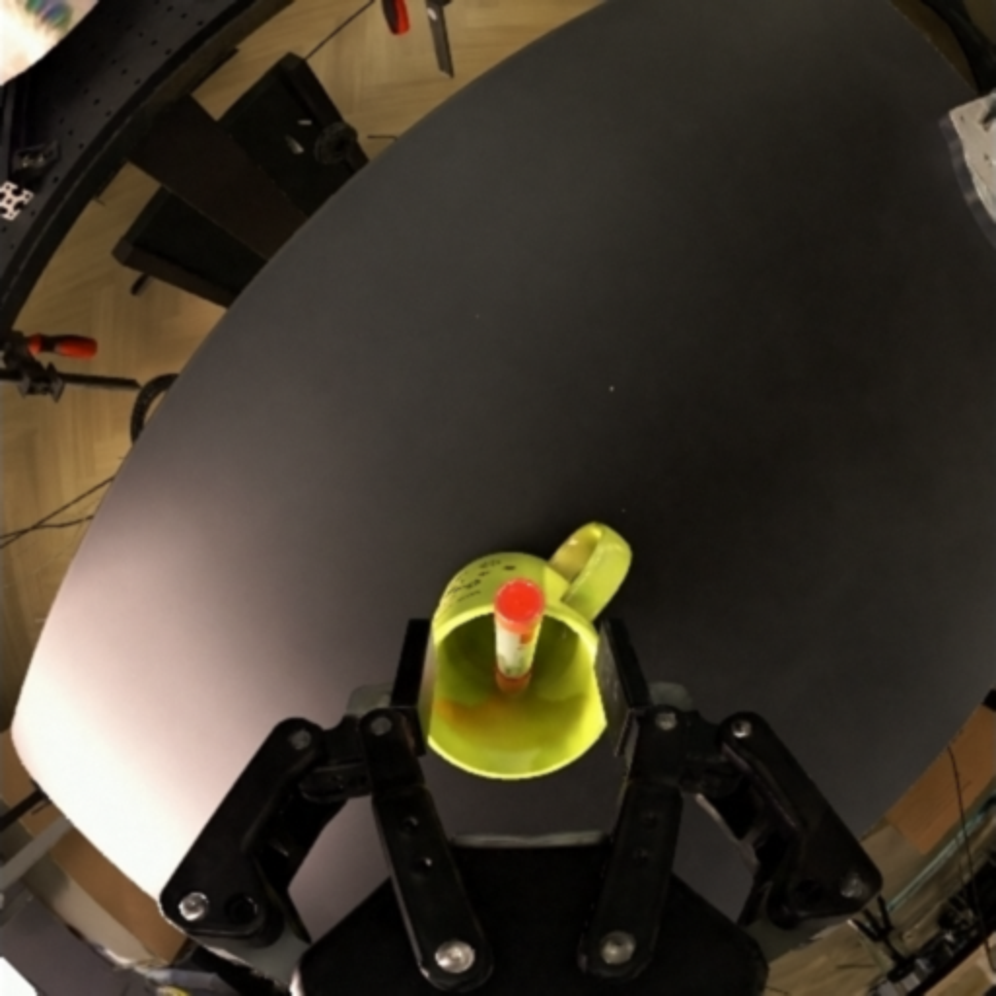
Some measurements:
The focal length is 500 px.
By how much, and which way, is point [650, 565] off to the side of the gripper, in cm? right: 8.4 cm
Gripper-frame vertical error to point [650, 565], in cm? down: 5.1 cm
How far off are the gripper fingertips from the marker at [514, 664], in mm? approximately 56 mm
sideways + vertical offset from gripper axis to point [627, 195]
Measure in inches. right: 2.9 in, then up: 6.4 in
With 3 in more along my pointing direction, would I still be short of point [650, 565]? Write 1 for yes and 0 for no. 1
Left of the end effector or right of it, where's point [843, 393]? right
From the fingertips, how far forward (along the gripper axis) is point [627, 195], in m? approximately 0.192 m
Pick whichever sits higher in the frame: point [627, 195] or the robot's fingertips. point [627, 195]
